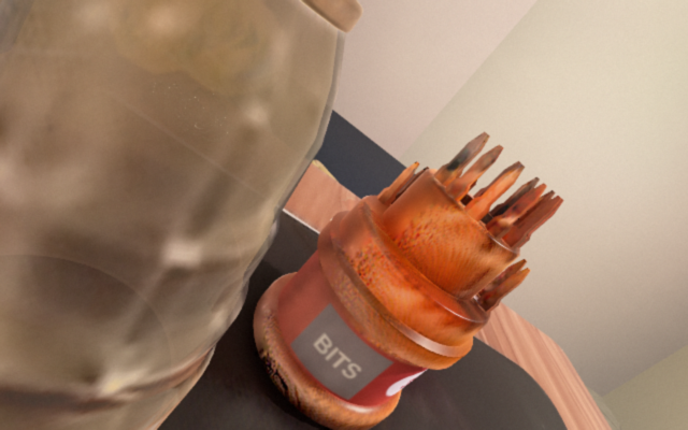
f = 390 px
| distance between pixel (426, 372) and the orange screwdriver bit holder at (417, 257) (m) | 0.083 |
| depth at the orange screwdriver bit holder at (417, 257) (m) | 0.091 |
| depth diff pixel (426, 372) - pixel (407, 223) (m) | 0.060 |
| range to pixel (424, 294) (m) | 0.085 |
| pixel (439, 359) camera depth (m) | 0.092 |
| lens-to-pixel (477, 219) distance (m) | 0.087 |
